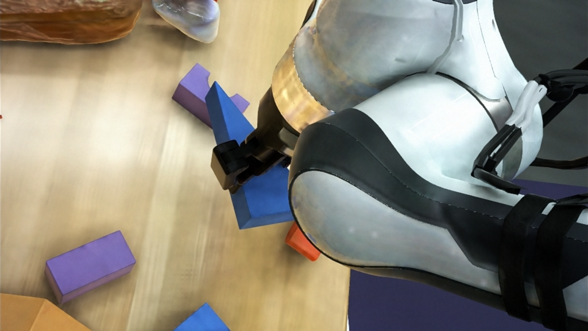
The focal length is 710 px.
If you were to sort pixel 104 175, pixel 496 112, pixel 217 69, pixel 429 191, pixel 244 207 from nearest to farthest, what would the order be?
pixel 429 191 < pixel 496 112 < pixel 244 207 < pixel 104 175 < pixel 217 69

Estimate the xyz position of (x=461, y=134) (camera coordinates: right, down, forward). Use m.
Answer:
(0.099, -0.018, 0.420)

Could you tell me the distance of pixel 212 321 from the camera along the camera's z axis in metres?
0.692

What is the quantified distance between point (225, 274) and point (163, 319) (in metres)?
0.082

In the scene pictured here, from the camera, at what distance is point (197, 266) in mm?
750

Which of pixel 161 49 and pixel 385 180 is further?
pixel 161 49

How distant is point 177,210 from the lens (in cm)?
76.6

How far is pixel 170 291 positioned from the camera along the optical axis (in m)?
0.728

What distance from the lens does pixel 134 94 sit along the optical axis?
2.636 feet

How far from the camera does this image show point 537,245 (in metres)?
0.334

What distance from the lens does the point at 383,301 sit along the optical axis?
0.945 metres

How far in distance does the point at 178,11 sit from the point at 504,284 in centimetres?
54.7

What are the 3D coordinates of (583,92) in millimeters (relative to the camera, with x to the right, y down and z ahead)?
(391, -99, 966)

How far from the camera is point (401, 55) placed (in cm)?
44.9

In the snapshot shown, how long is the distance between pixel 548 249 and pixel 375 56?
0.580 ft

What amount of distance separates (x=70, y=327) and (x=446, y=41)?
435 millimetres

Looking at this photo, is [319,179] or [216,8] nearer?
[319,179]

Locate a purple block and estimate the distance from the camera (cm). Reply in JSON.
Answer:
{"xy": [66, 278], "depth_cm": 65.9}
